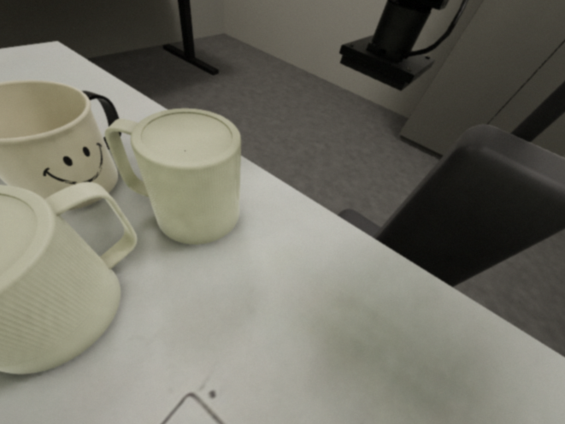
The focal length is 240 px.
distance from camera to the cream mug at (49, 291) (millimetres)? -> About 119 millimeters
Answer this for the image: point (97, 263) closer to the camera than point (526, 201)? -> Yep
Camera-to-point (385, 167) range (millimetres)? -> About 1713 millimeters
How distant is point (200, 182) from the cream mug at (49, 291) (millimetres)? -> About 105 millimeters
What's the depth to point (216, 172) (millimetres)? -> About 177 millimeters
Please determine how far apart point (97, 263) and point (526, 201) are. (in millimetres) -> About 500 millimeters
